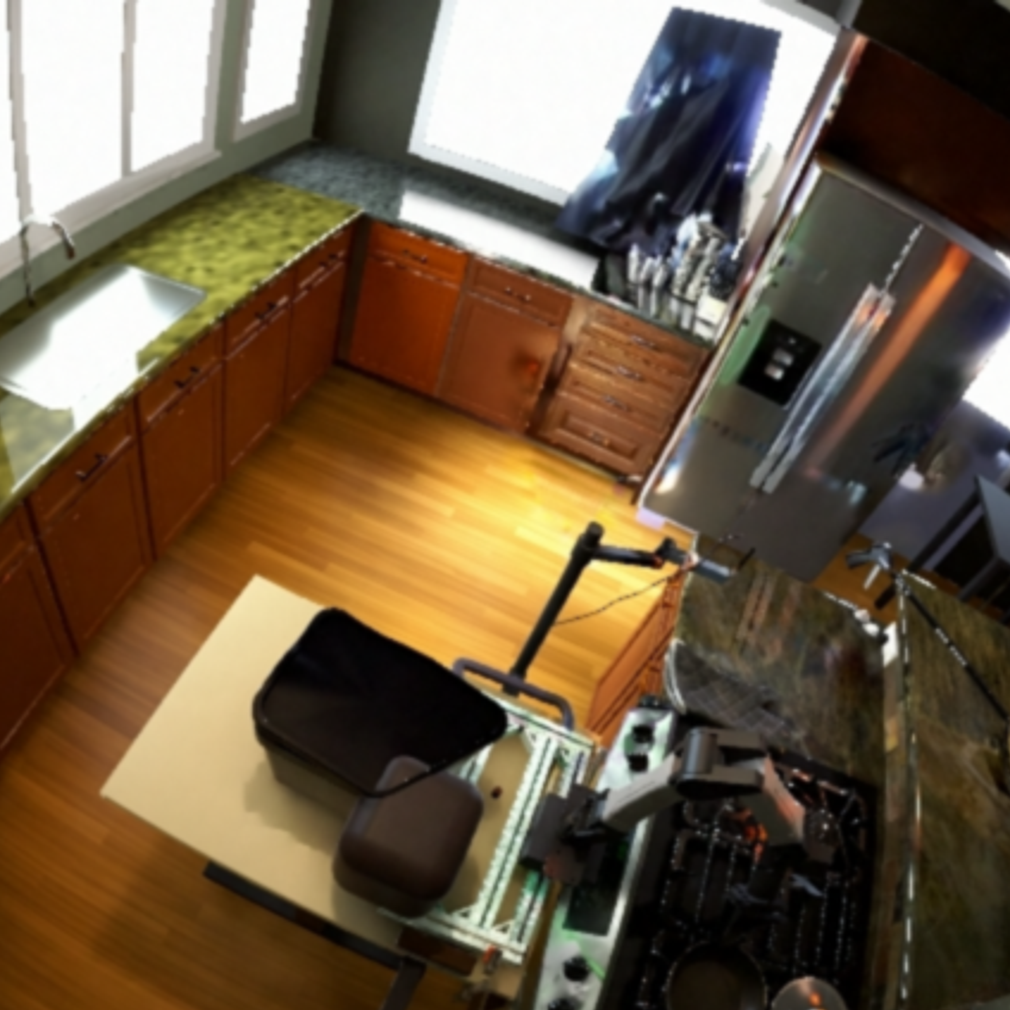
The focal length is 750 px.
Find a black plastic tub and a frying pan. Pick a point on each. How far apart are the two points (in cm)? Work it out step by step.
Black plastic tub: pixel (341, 672), depth ≈ 128.1 cm
Frying pan: pixel (703, 987), depth ≈ 110.9 cm
Gap in the image plane ≈ 83.4 cm
Depth gap = 128.1 − 110.9 = 17.2 cm
Distance = √(gap in the image plane² + depth gap²) = √(83.4² + 17.2²) = 85.2 cm
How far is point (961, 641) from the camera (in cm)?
166.2
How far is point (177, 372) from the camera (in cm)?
204.5
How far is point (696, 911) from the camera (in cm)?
121.0
